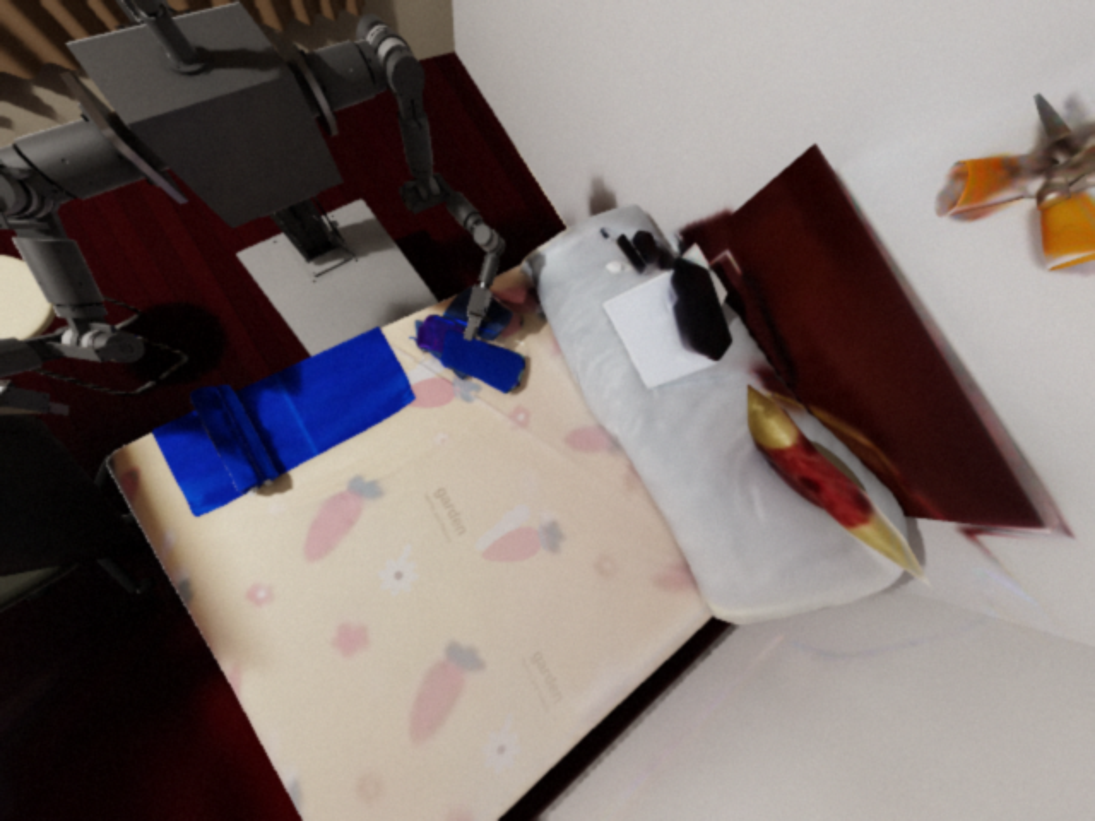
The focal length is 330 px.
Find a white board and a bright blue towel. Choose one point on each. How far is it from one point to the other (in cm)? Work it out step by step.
White board: pixel (649, 349), depth ≈ 111.4 cm
Bright blue towel: pixel (291, 414), depth ≈ 103.3 cm
Gap across the image ≈ 117.0 cm
Depth gap = 111.4 − 103.3 = 8.1 cm
Total distance = √(gap across the image² + depth gap²) = √(117.0² + 8.1²) = 117.3 cm
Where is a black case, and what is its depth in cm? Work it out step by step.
Location: (702, 320)
Opposite edges: (677, 256), (712, 360)
Apparent size = √((712 − 677)² + (360 − 256)²) = 110 px
Physical size ≈ 37.0 cm
Distance from the camera = focal length × physical size / apparent size = 330 × 37.0 / 110 = 111.0 cm
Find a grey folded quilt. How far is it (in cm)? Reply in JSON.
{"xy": [719, 505], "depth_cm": 109.5}
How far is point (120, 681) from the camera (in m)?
1.256
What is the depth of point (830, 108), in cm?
82.6
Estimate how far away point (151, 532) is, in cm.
92.1
